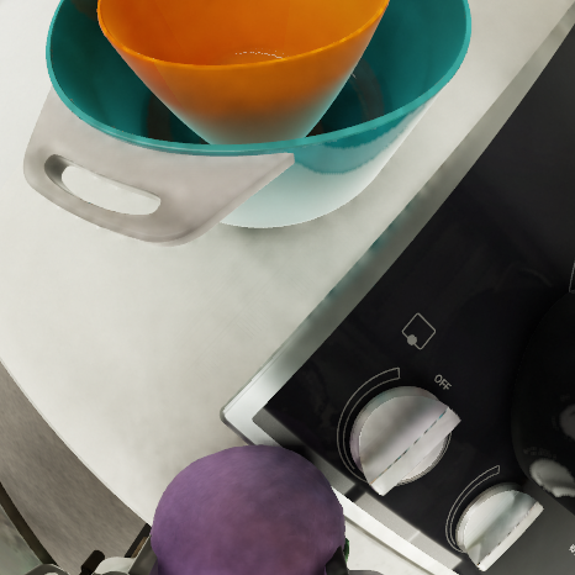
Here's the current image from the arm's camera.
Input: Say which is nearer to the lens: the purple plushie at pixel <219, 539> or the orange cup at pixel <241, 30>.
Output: purple plushie
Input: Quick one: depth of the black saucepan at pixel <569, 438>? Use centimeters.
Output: 8.7
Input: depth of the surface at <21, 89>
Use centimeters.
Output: 14.6
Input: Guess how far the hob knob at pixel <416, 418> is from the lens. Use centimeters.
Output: 12.1
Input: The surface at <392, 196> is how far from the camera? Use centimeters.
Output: 14.2
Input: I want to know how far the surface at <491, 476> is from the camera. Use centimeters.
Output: 12.9
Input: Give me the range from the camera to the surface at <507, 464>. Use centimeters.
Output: 12.9
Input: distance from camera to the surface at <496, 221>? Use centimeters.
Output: 13.7
